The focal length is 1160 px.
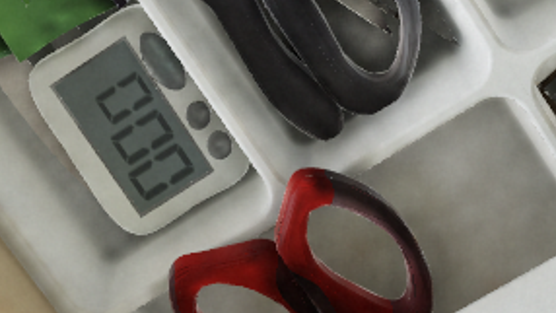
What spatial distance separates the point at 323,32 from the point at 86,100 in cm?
9.6

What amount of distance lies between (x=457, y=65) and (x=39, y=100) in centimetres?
16.0

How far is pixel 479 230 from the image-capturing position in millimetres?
476

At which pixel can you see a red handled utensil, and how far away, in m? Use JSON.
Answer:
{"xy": [312, 292], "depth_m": 0.431}

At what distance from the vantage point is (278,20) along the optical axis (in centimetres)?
42.3

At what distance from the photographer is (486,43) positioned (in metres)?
0.41

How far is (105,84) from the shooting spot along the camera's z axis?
17.45 inches

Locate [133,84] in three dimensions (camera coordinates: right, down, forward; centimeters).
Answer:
(-5.6, -2.8, 44.4)

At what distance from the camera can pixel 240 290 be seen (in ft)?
1.60

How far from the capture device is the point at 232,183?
45.8cm

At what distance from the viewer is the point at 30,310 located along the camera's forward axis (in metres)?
0.42

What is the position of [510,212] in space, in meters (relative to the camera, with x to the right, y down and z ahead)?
(0.093, 0.022, 0.473)

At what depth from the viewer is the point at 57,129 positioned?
44.7 cm
